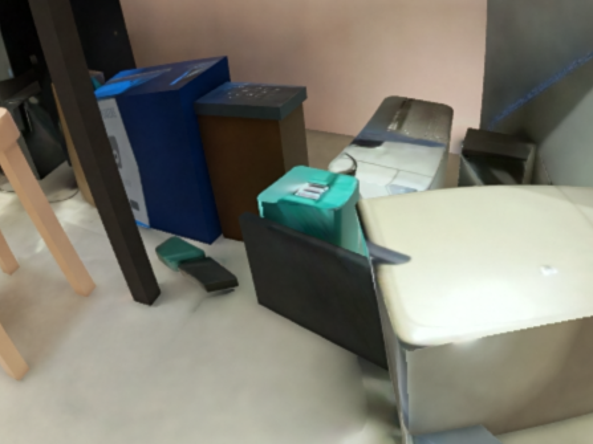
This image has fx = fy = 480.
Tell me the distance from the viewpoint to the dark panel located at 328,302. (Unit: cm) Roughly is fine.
75 centimeters
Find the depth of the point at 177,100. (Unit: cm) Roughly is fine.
85 centimeters
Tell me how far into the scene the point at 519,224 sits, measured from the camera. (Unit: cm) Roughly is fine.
62 centimeters
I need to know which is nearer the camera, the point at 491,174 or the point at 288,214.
the point at 288,214
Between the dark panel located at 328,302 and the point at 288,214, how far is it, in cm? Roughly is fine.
15 centimeters
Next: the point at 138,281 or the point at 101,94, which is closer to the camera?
the point at 138,281
